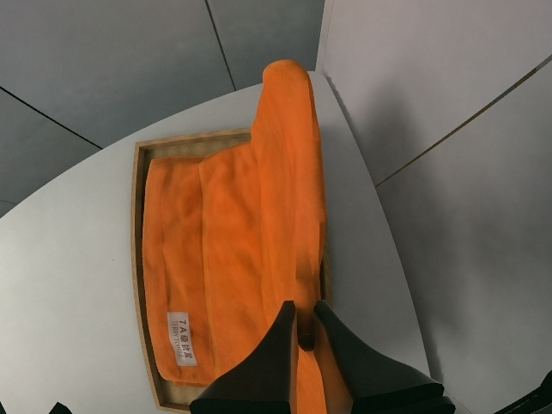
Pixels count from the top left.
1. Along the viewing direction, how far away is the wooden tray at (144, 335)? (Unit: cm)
The wooden tray at (144, 335) sits about 30.7 centimetres away.
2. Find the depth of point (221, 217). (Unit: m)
Roughly 0.318 metres.
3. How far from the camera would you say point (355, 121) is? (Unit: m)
I'd estimate 0.357 metres.
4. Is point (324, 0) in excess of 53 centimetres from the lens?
nope
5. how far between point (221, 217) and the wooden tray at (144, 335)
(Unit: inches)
About 8.2 inches apart.
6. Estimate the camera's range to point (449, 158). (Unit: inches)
Somewhere near 7.3 inches.
